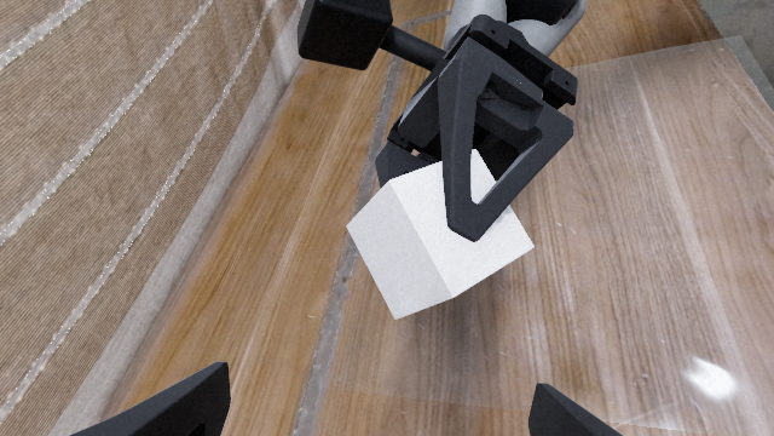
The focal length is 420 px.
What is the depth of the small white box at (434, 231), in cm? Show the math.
Physical span ≈ 5.3 cm
Opposite edges: (401, 175), (467, 288)
Span in pixels = √((467 - 401)² + (288 - 175)²) = 131 px
Depth = focal length × physical span / span in pixels = 420 × 5.3 / 131 = 17.0 cm
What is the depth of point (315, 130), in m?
0.747
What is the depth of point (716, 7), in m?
0.973
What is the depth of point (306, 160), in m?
0.692
